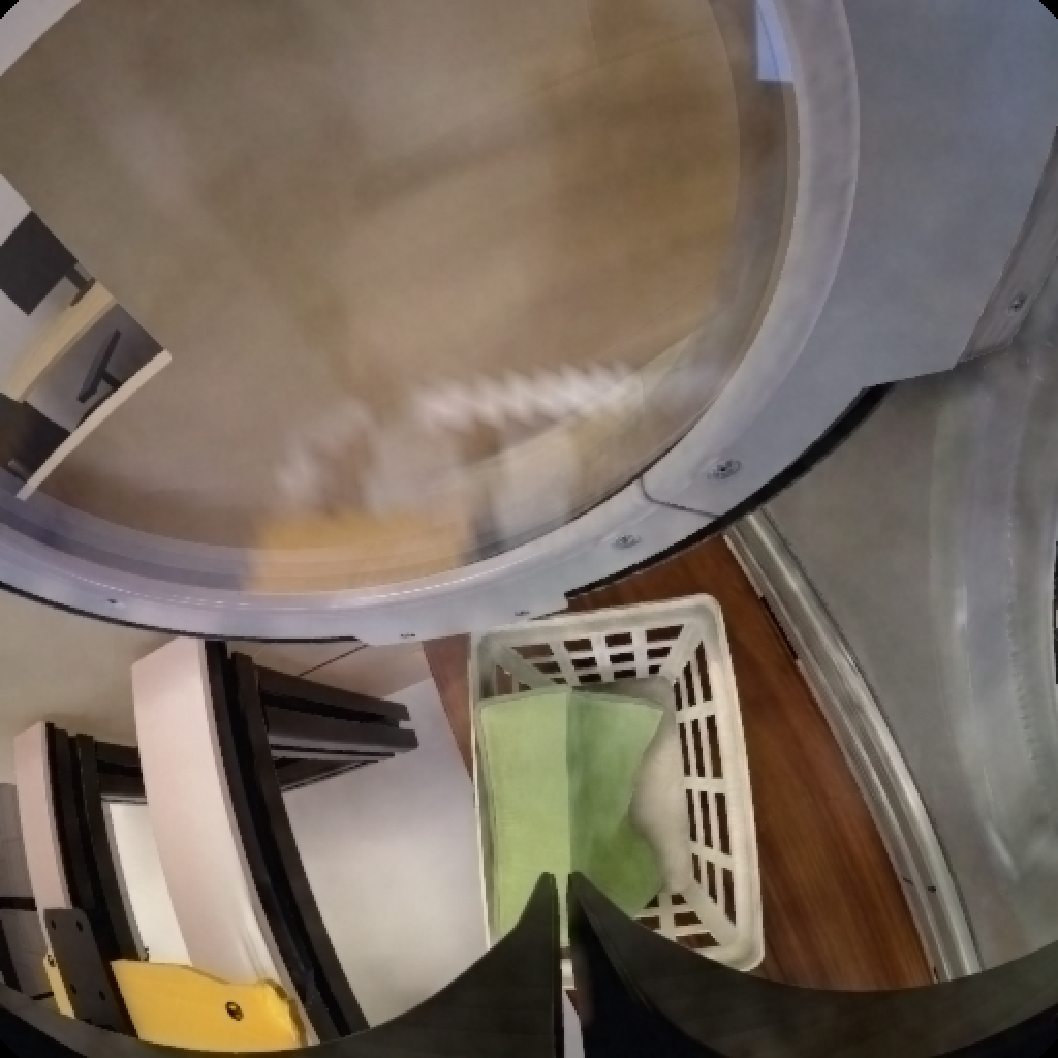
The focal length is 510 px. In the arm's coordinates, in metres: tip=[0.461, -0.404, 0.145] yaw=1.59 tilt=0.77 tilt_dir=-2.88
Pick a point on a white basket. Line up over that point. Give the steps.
White basket: at (662, 761)
Going straight down, the gripper lands at: (601, 822)
Error right in the picture ≈ 0.026 m
Error up in the picture ≈ 0.023 m
Picture right, in the arm's axes = (cos(yaw), sin(yaw)) = (cos(1.59), sin(1.59)) = (-0.019, 1.000)
Picture up, in the arm's axes = (-sin(yaw), cos(yaw)) = (-1.000, -0.019)
Move = error right · picture right + error up · picture up = 0.026 · (-0.019, 1.000) + 0.023 · (-1.000, -0.019) = (-0.023, 0.026) m
New position = tip + move = (0.461, -0.404) + (-0.023, 0.026) = (0.438, -0.378) m
Length of the move = √((-0.023)² + 0.026²) = 0.035 m
Lined up before the move (within 0.02 m)? 0.035 ≥ 0.02, so no
